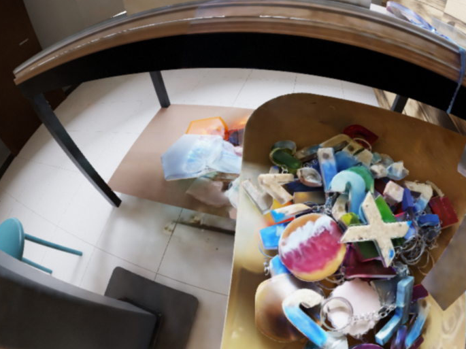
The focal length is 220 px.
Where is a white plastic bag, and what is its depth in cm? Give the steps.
Pixel: (179, 156)
Edge pixels: (161, 162), (233, 146)
Apparent size = sqrt((233 - 161)^2 + (162 - 146)^2) = 74 px
Real size: about 31.7 cm
Distance from the camera = focal length * real size / apparent size = 220 * 31.7 / 74 = 94.2 cm
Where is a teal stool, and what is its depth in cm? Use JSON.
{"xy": [9, 237], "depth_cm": 44.7}
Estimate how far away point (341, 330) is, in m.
0.127
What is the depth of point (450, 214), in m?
0.169
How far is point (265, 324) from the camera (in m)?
0.139
